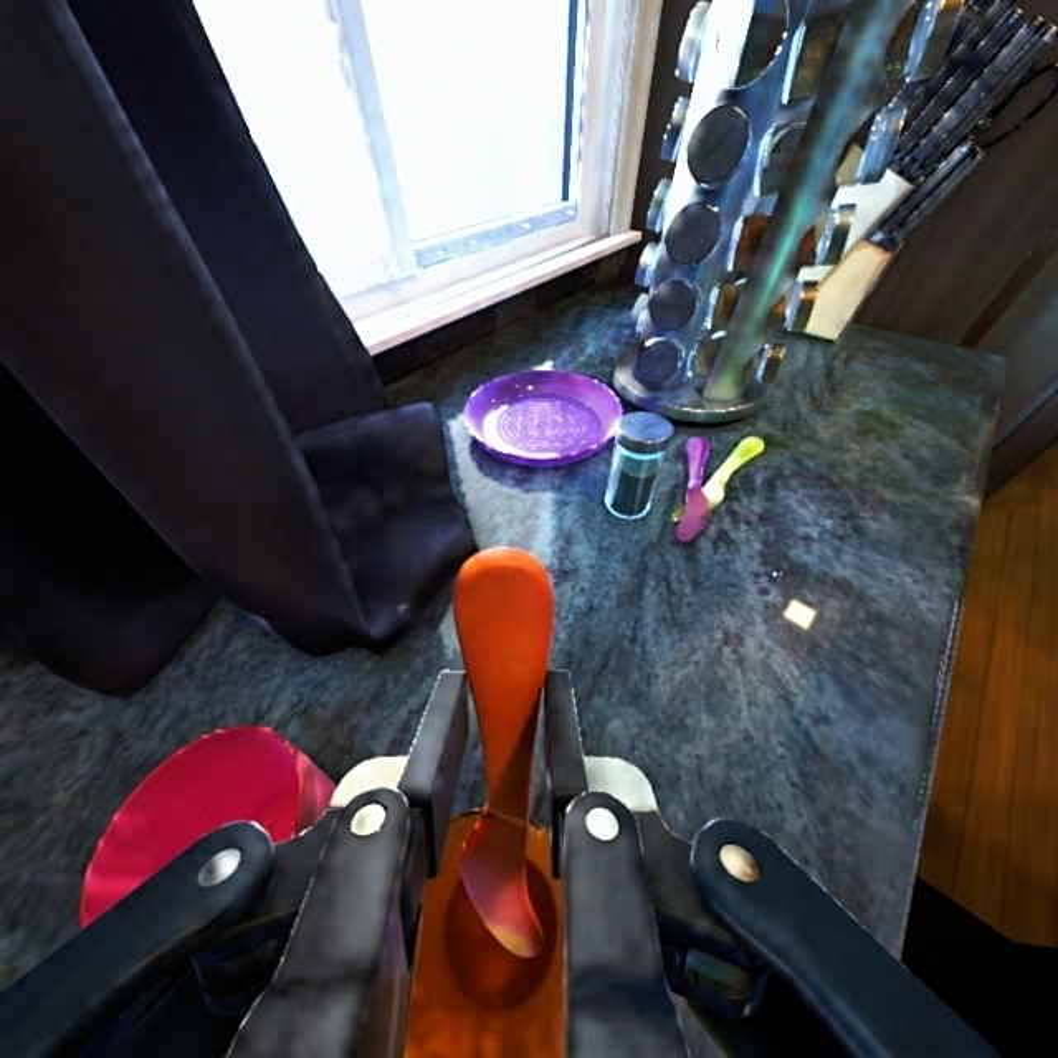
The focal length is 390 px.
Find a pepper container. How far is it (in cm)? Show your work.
Pixel: (629, 496)
Edges: (608, 477), (656, 486)
Span in pixels = √((656 − 608)² + (486 − 477)²) = 49 px
True span ≈ 4.2 cm
Depth = focal length × true span / span in pixels = 390 × 4.2 / 49 = 33.4 cm
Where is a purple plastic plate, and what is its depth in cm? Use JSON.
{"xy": [562, 433], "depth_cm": 46.0}
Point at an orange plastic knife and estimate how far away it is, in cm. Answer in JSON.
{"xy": [493, 653], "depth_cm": 9.3}
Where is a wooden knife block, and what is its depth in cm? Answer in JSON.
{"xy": [843, 306], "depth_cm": 56.8}
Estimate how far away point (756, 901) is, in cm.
5.0
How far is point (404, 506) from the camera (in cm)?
37.8
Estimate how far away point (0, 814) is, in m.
0.229
